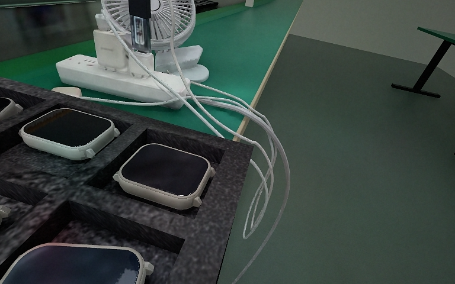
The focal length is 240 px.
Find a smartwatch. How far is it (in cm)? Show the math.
Position in the image: (163, 180)
Endpoints: (125, 161), (204, 188)
Size in pixels = sqrt((204 - 125)^2 + (188 - 161)^2) = 83 px
Physical size: about 4.8 cm
Distance = focal length * physical size / size in pixels = 240 * 4.8 / 83 = 13.9 cm
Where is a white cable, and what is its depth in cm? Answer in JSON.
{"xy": [178, 68], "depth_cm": 29.1}
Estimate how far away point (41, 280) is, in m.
0.084
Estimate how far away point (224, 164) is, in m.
0.148
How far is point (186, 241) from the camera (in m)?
0.104
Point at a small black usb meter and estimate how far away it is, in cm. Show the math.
Position in the image: (143, 18)
Endpoints: (130, 26), (149, 26)
Size in pixels = 149 - 130 = 19 px
Physical size: about 2.6 cm
Distance = focal length * physical size / size in pixels = 240 * 2.6 / 19 = 32.8 cm
